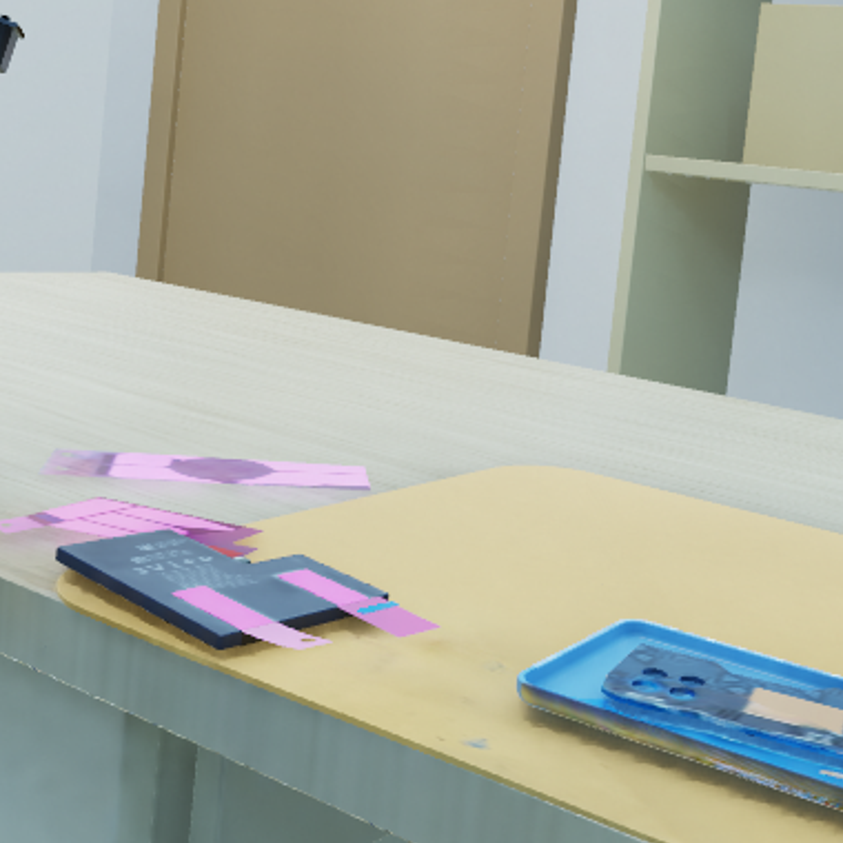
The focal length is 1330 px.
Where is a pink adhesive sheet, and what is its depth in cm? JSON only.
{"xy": [291, 478], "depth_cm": 58.0}
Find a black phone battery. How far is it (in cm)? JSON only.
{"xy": [240, 615], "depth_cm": 38.9}
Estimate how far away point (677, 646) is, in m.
0.409
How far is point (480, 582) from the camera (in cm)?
46.7
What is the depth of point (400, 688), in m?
0.366
